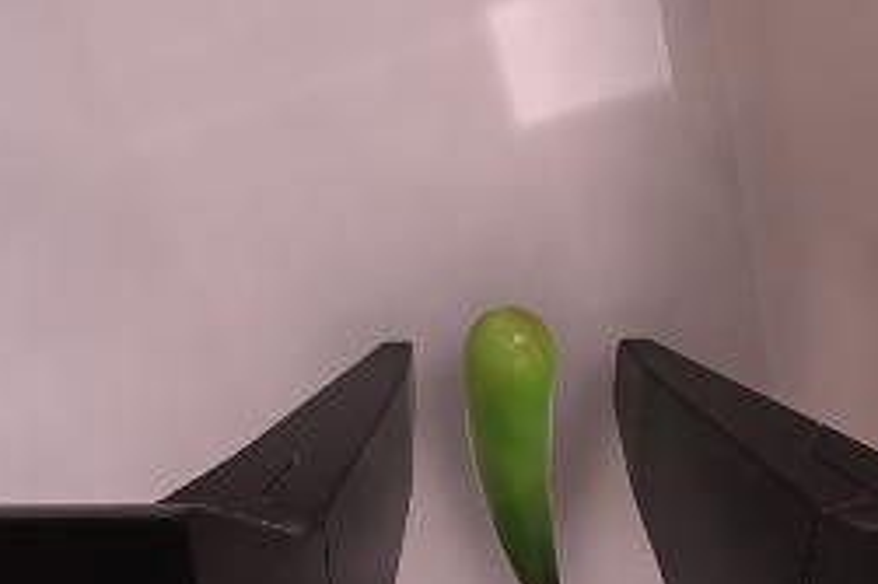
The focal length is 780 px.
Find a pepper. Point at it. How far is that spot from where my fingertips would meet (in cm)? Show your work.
Where the fingertips would meet: pixel (514, 375), depth ≈ 11.2 cm
Pepper: pixel (522, 344), depth ≈ 9.9 cm
Ahead = object depth - fingertip depth = 9.9 - 11.2 = -1.3 cm
Right of the fingertips ≈ 0.0 cm
Down from the fingertips ≈ -0.5 cm
Distance = √(ahead² + right² + down²) = √((-1.3)² + 0.0² + (-0.5)²) = 1.4 cm
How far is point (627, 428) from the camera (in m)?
0.10
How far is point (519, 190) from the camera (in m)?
0.10
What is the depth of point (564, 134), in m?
0.10
